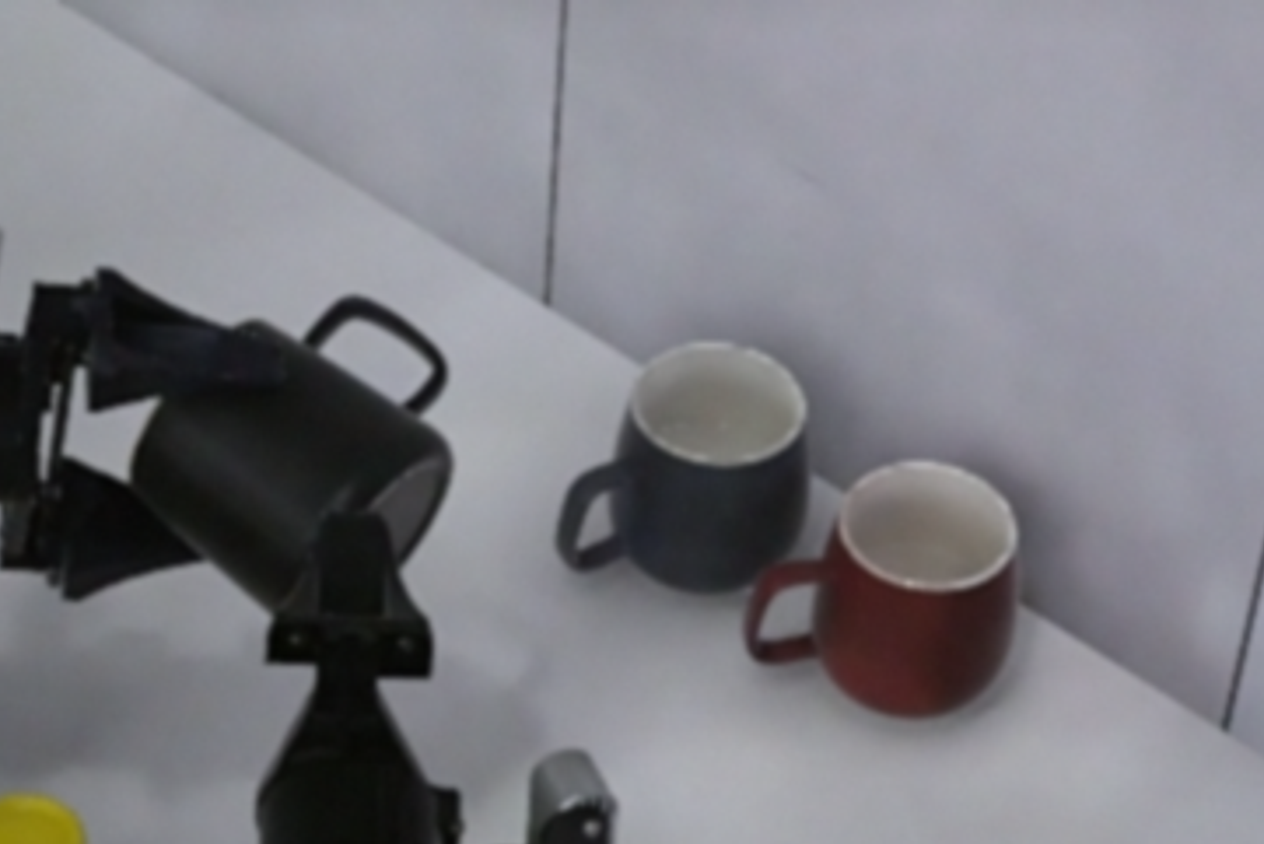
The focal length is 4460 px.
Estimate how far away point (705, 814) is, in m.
1.94
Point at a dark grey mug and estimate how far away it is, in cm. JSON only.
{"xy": [688, 513], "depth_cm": 198.0}
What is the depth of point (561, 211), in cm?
210.6
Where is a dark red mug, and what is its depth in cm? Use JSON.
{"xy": [877, 579], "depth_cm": 192.8}
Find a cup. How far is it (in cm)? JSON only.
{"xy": [358, 450], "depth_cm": 163.8}
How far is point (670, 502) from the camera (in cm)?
198.0
